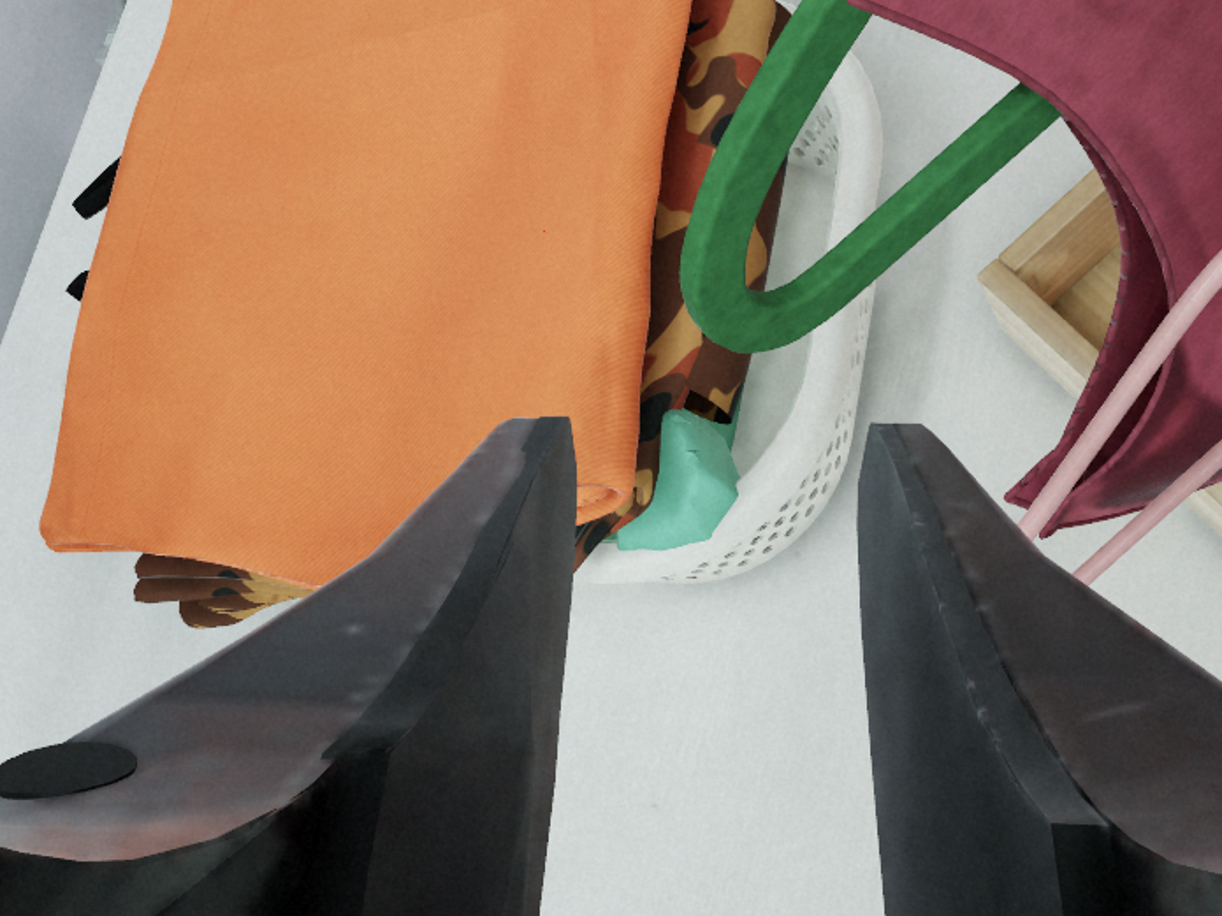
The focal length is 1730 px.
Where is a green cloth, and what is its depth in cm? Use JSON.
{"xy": [686, 473], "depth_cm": 59.6}
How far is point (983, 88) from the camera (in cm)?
73.0
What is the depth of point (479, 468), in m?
0.131
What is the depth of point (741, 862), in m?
0.667
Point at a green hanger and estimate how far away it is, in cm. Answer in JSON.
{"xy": [816, 296], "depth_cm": 29.1}
